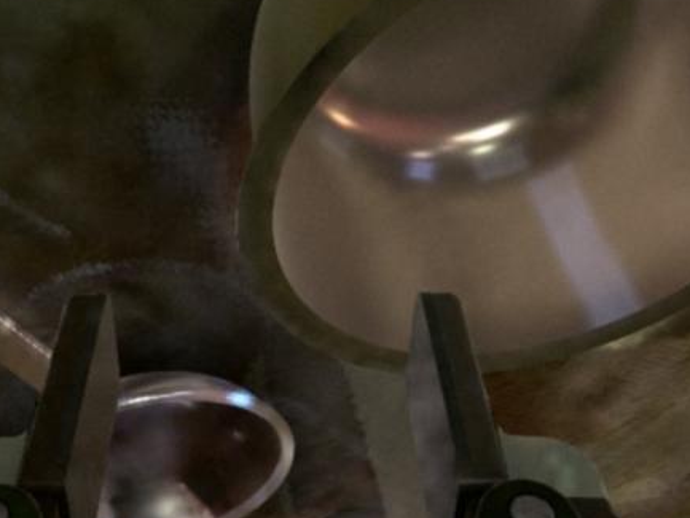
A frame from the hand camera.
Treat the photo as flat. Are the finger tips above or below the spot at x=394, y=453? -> above
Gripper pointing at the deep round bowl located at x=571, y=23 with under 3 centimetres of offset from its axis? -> no
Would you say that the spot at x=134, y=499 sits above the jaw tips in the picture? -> no
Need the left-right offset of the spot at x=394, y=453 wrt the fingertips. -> right 5.0 centimetres
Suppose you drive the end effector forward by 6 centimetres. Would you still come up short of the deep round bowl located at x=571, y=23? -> yes
